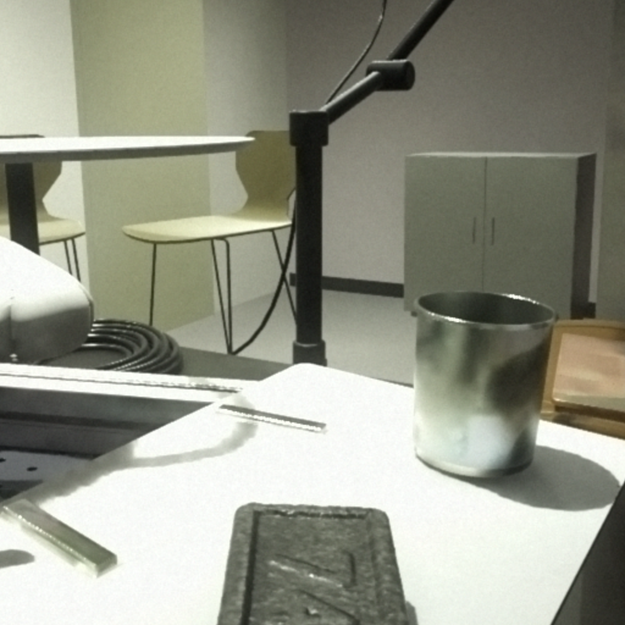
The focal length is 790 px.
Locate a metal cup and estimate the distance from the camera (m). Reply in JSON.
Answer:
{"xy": [464, 375], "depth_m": 0.336}

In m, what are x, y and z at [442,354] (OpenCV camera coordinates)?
(0.056, 0.018, 0.340)

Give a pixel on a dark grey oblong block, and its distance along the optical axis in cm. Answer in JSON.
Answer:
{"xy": [320, 593], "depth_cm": 21.9}

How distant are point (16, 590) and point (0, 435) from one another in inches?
9.66

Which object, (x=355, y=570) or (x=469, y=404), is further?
(x=469, y=404)

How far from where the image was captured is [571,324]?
127.4cm

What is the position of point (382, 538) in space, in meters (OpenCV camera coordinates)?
(0.022, 0.069, 0.244)

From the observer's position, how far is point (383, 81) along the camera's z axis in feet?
2.40

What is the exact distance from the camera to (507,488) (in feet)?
1.12

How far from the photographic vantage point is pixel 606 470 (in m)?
0.36

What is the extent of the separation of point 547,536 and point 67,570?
0.18 metres

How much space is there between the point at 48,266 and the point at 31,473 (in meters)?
0.25

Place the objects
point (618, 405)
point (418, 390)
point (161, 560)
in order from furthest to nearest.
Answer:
point (618, 405) > point (418, 390) > point (161, 560)

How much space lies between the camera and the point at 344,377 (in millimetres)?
470

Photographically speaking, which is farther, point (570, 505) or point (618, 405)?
point (618, 405)

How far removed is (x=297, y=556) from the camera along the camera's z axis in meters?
0.24

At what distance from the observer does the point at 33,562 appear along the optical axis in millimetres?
274

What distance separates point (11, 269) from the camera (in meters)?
0.64

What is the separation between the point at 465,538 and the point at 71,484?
0.16 m
